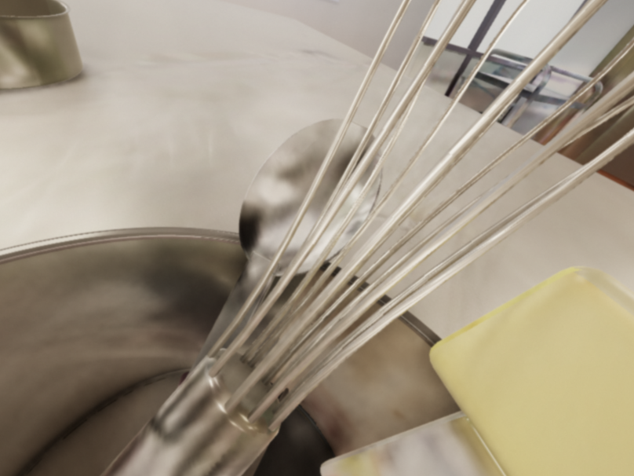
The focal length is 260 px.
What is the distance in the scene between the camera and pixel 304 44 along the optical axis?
42.21 inches

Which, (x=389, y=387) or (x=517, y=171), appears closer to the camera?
(x=517, y=171)

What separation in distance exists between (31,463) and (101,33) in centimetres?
76.1

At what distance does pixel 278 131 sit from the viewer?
0.387m

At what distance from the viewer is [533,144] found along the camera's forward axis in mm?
770

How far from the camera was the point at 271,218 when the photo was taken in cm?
8.0

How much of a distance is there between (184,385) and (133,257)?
0.130ft

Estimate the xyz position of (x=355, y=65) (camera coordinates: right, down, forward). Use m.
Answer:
(0.132, -0.662, 0.995)

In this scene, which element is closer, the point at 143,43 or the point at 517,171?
the point at 517,171

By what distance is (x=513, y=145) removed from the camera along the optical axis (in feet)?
0.266

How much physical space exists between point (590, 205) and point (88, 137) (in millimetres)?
774

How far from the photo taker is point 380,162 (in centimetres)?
7.2

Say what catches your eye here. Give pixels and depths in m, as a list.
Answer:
- steel whisk [205, 422]: 0.046 m

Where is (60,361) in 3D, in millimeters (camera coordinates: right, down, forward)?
(-89, 42, 81)

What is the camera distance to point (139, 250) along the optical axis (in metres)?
0.068

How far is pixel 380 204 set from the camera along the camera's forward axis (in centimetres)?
7.3

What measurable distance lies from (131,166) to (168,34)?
657 millimetres

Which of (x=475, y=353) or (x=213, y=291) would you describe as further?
(x=213, y=291)
